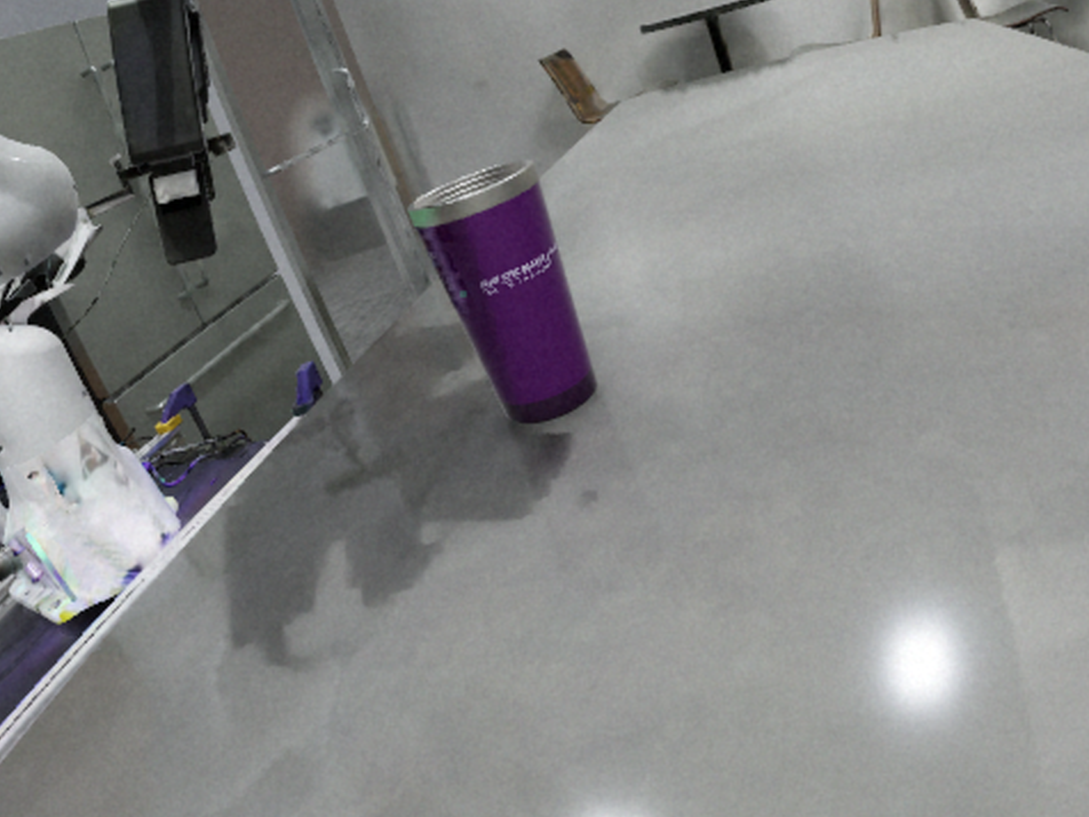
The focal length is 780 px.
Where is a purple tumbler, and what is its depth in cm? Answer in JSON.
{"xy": [499, 312], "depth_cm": 47.3}
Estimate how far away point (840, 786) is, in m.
0.214
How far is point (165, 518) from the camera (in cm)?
66.2
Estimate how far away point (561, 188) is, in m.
1.179
